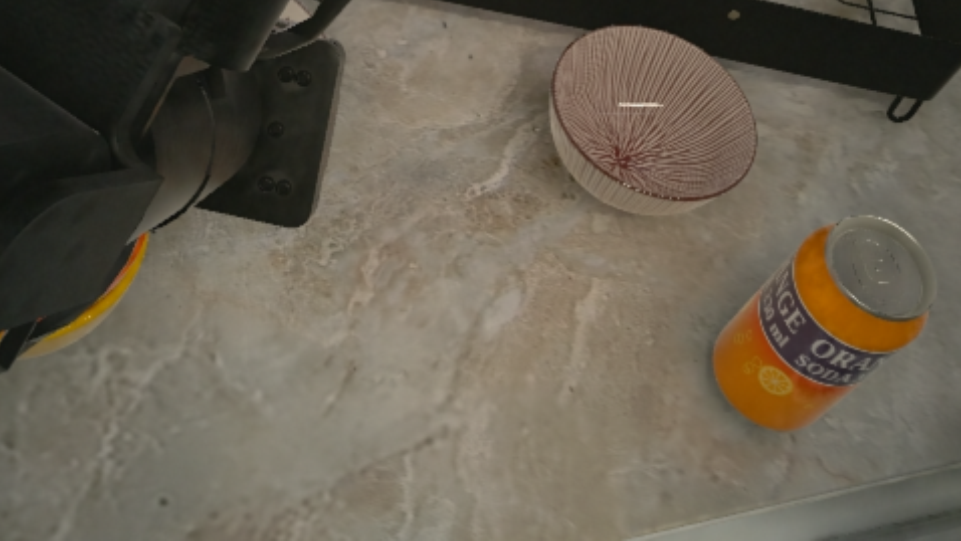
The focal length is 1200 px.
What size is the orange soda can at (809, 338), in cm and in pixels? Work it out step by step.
True size ≈ 12.0 cm
Edge pixels: (738, 411), (911, 237)
Apparent size = √((911 − 738)² + (411 − 237)²) = 245 px
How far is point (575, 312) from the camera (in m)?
0.614
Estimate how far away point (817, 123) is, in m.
0.738
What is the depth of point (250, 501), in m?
0.518
